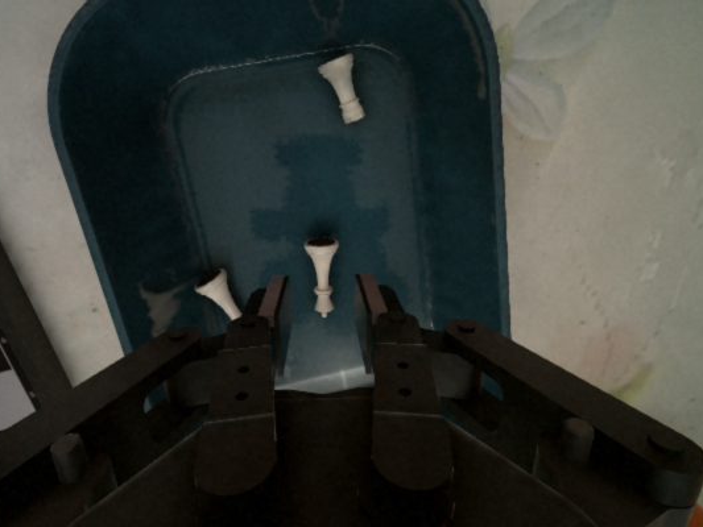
Query: Find the depth of pixel x=468, y=212.
Result: Roughly 7.1 inches.
Query: Identify whichever of pixel x=686, y=17 and pixel x=492, y=340 lies farther from the camera.
Result: Looks like pixel x=686, y=17.
Query: camera to pixel x=135, y=439 distance pls
Result: The camera is 3.5 inches from pixel x=135, y=439.
